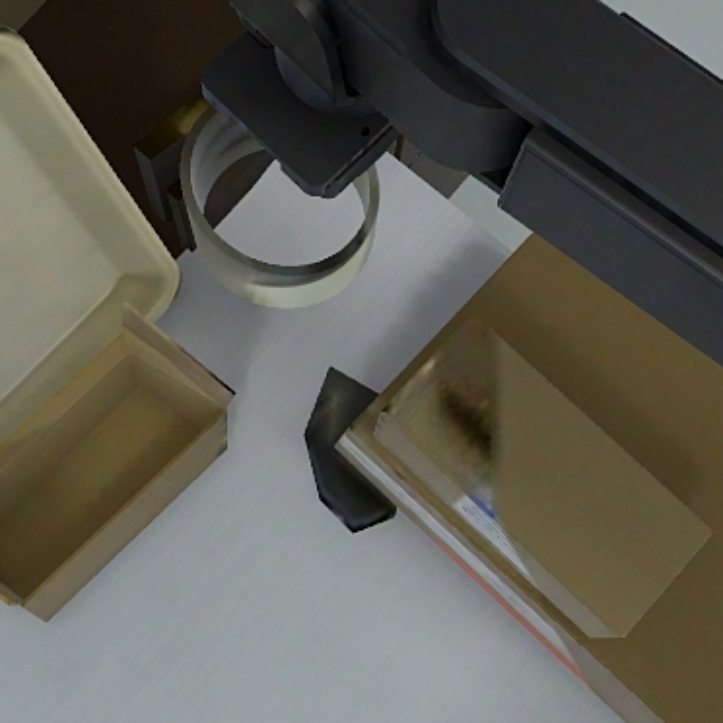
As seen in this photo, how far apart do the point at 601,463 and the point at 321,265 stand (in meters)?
0.185

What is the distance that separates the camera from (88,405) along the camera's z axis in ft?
2.703

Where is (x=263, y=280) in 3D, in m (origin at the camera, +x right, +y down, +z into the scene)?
(-0.043, -0.035, 0.607)

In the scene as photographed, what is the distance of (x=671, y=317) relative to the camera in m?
0.455

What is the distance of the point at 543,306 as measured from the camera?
779mm

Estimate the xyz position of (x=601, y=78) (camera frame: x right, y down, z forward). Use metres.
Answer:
(0.072, -0.085, 0.409)

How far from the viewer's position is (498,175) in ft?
1.561

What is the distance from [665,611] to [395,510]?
193mm

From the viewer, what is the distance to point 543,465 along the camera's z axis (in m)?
0.683

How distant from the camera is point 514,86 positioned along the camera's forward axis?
0.407 m

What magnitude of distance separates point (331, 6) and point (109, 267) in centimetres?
44.4

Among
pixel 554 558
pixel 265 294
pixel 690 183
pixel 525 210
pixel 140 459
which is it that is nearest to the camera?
pixel 690 183

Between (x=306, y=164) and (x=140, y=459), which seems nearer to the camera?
(x=306, y=164)

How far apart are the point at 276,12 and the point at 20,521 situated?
0.495 metres

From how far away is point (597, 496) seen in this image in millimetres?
681

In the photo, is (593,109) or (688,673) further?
(688,673)

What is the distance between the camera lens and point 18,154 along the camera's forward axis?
732 millimetres
